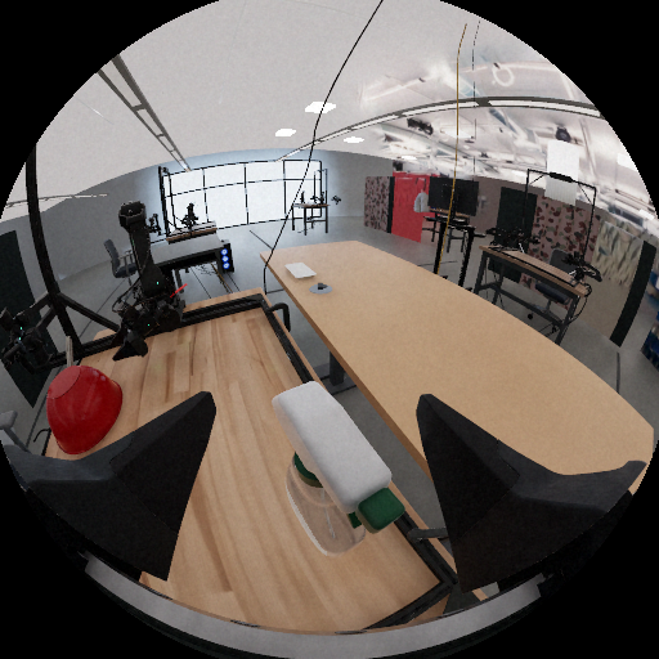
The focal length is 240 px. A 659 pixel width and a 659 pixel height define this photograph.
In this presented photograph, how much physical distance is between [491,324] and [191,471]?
0.796 m

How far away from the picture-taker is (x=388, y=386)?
0.438 meters

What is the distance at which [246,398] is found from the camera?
18.31 inches

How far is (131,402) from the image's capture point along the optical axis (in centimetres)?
41.6

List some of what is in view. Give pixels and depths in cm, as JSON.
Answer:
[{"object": "clear spray bottle", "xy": [330, 510], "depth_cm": 15.1}, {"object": "red bowl", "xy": [76, 400], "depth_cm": 28.2}]

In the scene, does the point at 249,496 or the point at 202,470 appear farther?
the point at 202,470

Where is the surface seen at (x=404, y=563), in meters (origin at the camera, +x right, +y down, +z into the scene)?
(0.102, 0.316, 0.201)

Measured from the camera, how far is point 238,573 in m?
0.183

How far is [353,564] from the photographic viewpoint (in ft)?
0.680

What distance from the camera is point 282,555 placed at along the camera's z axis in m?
0.217

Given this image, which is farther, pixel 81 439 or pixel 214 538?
pixel 81 439

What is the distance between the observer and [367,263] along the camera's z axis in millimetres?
1079

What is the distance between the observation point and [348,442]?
0.094 m

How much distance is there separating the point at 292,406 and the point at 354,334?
484mm

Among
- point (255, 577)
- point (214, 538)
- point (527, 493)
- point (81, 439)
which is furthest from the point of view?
point (81, 439)

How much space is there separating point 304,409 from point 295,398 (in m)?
0.011

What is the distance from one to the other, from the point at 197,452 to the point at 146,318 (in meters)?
0.595

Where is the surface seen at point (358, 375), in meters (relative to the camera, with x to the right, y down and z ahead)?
(0.057, 0.090, 0.466)
